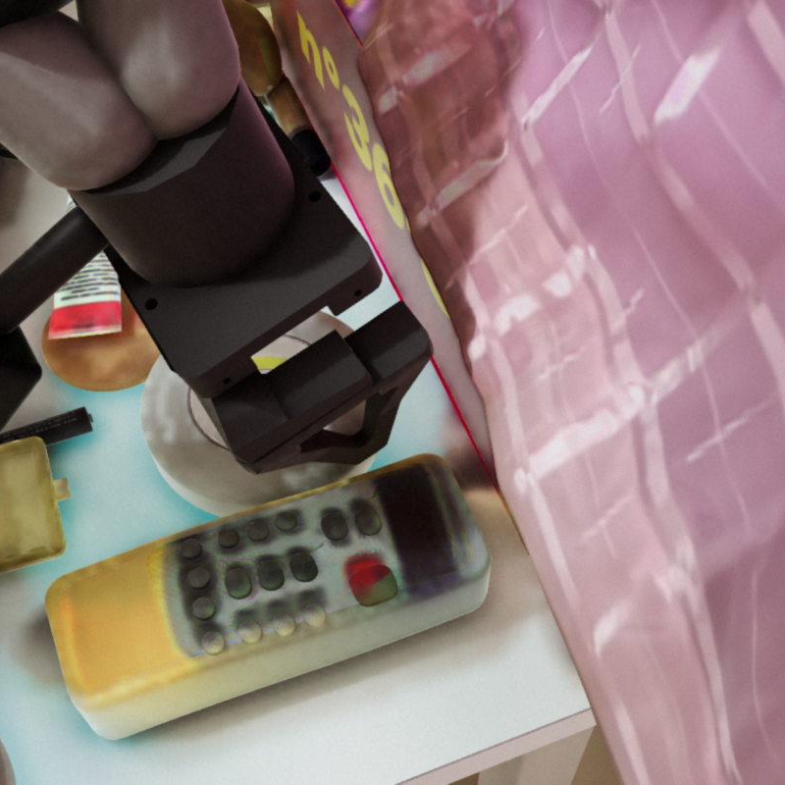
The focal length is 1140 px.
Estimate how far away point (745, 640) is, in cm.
23.2
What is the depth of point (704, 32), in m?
0.253
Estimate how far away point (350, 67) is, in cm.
43.5
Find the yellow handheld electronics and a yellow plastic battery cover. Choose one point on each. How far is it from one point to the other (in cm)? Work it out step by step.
Yellow handheld electronics: pixel (400, 561), depth ≈ 37.8 cm
Yellow plastic battery cover: pixel (11, 493), depth ≈ 41.8 cm
Offset across the image ≈ 14.6 cm
Depth offset = 41.8 − 37.8 = 4.0 cm
Distance = √(offset across the image² + depth offset²) = √(14.6² + 4.0²) = 15.1 cm
